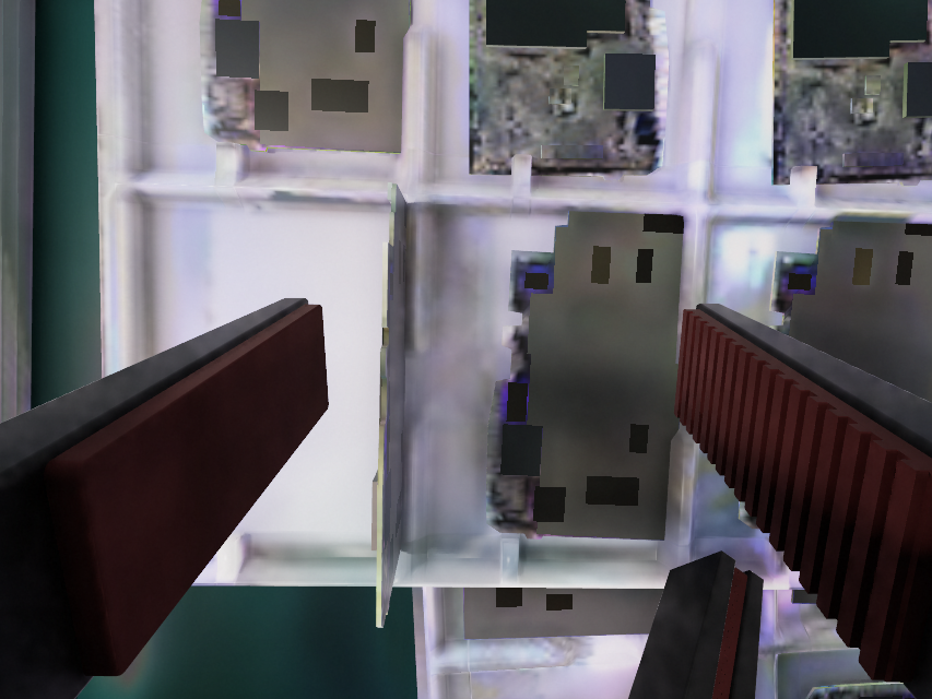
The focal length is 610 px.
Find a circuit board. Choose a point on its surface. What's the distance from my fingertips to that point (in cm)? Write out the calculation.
Where the fingertips would meet: at (502, 351), depth ~ 12.5 cm
Circuit board: at (384, 490), depth ~ 12.6 cm
Forward = object depth - fingertip depth = 12.6 - 12.5 = 0.1 cm
Right of the fingertips ~ -2.4 cm
Down from the fingertips ~ 2.9 cm
Distance = sqrt(forward**2 + right**2 + down**2) = sqrt(0.1**2 + (-2.4)**2 + 2.9**2) = 3.8 cm
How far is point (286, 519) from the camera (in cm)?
17.6
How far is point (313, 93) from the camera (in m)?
0.16
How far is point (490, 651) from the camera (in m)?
0.19
